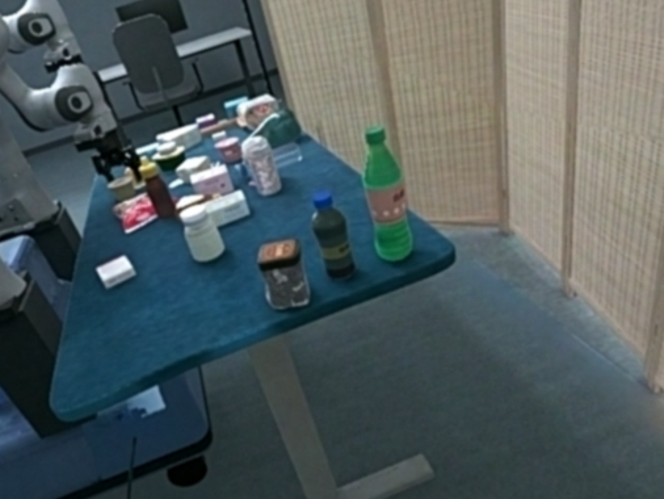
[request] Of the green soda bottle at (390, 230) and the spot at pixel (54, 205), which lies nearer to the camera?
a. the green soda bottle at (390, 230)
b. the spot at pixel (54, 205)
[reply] a.
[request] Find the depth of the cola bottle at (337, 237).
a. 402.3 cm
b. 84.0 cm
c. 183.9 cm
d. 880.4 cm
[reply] b.
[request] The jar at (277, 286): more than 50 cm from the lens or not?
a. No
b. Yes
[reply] b.
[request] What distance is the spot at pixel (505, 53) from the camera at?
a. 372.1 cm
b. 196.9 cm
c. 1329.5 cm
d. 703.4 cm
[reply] b.
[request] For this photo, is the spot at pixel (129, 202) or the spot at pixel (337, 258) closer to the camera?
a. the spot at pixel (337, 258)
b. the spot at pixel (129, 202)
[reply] a.
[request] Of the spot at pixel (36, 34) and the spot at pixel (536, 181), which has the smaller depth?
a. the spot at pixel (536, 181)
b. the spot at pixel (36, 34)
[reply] b.
